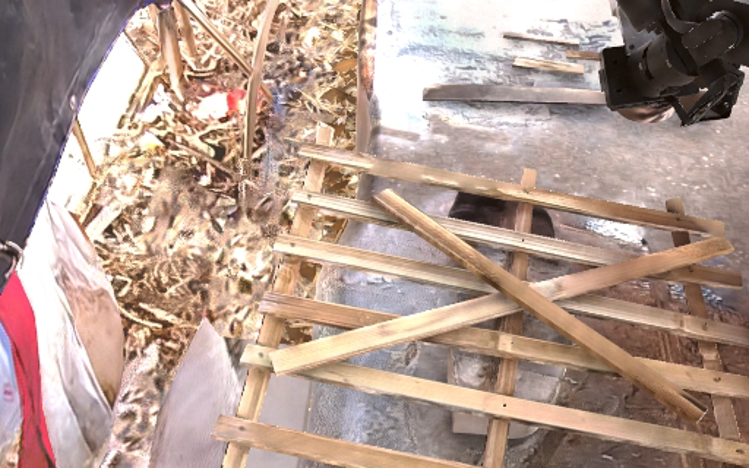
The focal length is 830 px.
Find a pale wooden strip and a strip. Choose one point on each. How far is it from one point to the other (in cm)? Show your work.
Pale wooden strip: pixel (577, 43), depth ≈ 135.7 cm
Strip: pixel (506, 284), depth ≈ 85.7 cm
Gap across the image ≈ 41.4 cm
Depth gap = 135.7 - 85.7 = 50.0 cm
Straight-line distance = √(gap across the image² + depth gap²) = √(41.4² + 50.0²) = 64.9 cm
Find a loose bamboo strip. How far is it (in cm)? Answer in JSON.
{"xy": [293, 363], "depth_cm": 79.2}
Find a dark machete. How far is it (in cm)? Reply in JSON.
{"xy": [585, 97], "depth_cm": 124.4}
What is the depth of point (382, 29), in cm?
139.0
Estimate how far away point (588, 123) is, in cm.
122.6
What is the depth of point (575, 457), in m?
0.86
